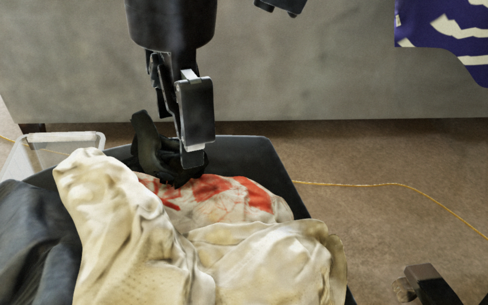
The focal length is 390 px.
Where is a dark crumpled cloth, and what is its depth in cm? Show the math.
Pixel: (159, 163)
Edge pixels: (134, 134), (198, 178)
Size in the image = √((198 - 134)² + (178 - 134)²) = 78 px
Actual size ≈ 8.3 cm
Depth = focal length · actual size / size in the image = 390 · 8.3 / 78 = 41.5 cm
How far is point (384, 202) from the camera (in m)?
1.243
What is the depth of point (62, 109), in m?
1.218
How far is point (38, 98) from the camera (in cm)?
117.4
